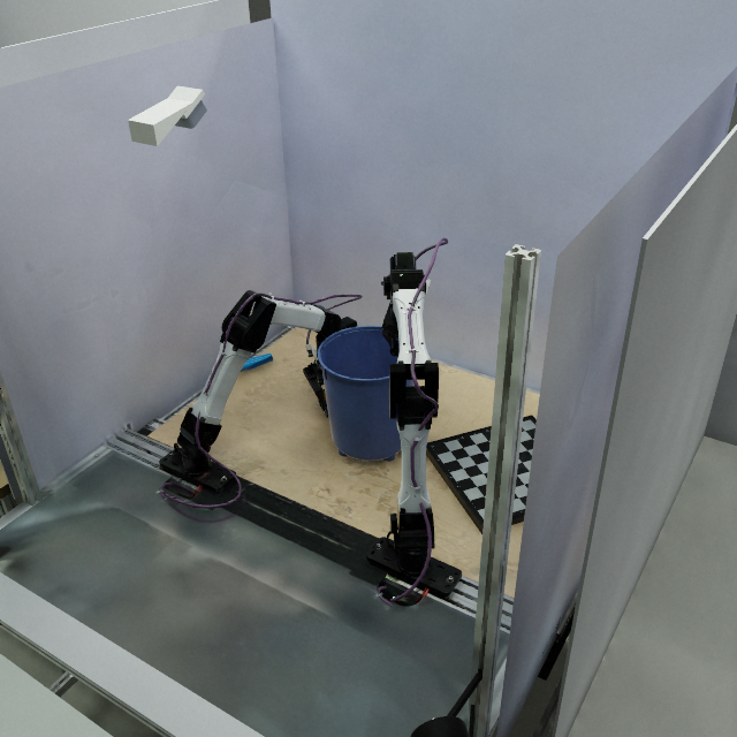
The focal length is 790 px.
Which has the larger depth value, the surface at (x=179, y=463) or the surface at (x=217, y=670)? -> the surface at (x=179, y=463)
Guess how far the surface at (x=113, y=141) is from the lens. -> 1.80m
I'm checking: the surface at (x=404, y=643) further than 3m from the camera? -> nope
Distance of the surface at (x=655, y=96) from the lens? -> 1.70m
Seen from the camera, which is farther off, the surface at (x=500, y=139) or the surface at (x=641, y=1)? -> the surface at (x=500, y=139)
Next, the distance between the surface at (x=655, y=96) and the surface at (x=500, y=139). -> 0.38m
